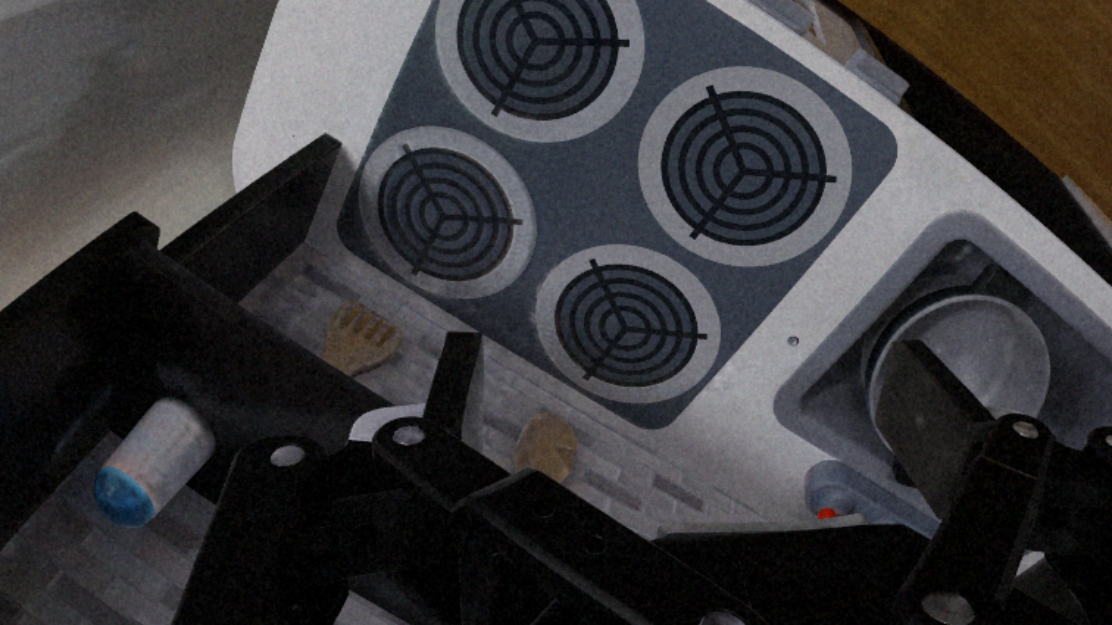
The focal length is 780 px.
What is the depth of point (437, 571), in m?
0.115
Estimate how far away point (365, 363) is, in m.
0.452
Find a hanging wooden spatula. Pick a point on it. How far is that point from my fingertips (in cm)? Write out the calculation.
Where the fingertips would meet: at (678, 350), depth ≈ 17.2 cm
Hanging wooden spatula: at (378, 343), depth ≈ 46.9 cm
Forward = object depth - fingertip depth = 46.9 - 17.2 = 29.7 cm
Right of the fingertips ≈ -14.2 cm
Down from the fingertips ≈ 1.3 cm
Distance = sqrt(forward^2 + right^2 + down^2) = sqrt(29.7^2 + (-14.2)^2 + 1.3^2) = 32.9 cm
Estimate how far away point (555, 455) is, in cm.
47.5
